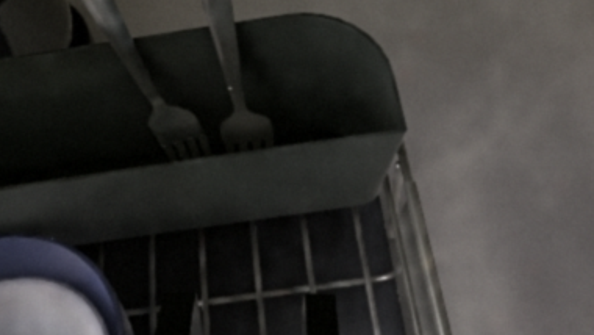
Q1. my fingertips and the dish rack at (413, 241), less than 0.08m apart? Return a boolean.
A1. false

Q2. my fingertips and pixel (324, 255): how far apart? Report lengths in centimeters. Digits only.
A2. 22

